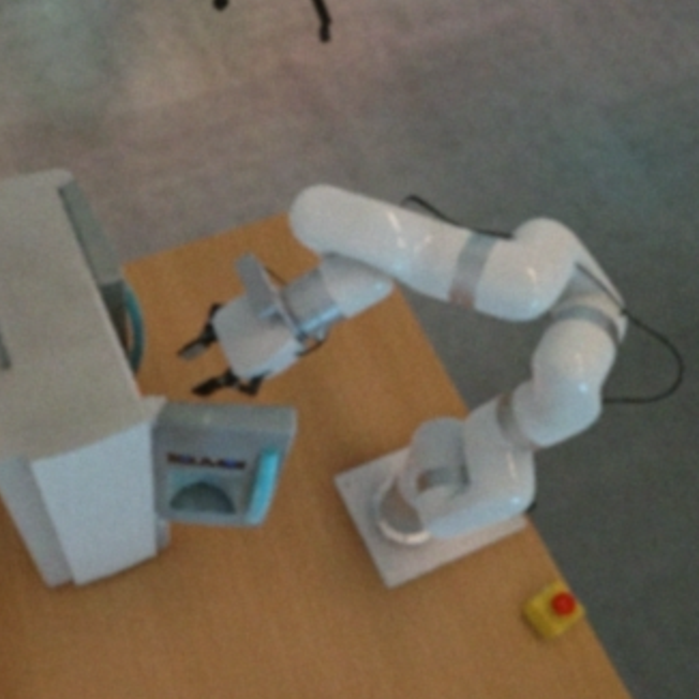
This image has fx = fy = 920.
(1) does the toy fridge at x=112, y=474 sit closer to the lens than the stop button at x=549, y=622 does
Solution: Yep.
(2) how far the stop button at x=549, y=622 from the toy fridge at x=112, y=474
I need it in m. Just the number.
Solution: 0.82
(3) Compare the depth of the spot at x=361, y=652 and the spot at x=24, y=382; which is closer to the camera?
Solution: spot at x=24, y=382
(4) Which object has the greater depth, the spot at x=320, y=247 or the spot at x=80, y=652?
Solution: spot at x=80, y=652
(5) Looking at this photo, what's the depth of the spot at x=466, y=537 in m? Just the number.
Solution: 1.64
(6) When you look at this photo, can you tell me which of the two, the spot at x=322, y=236 or the spot at x=361, y=483, is positioned farther away from the camera that took it?
Solution: spot at x=361, y=483
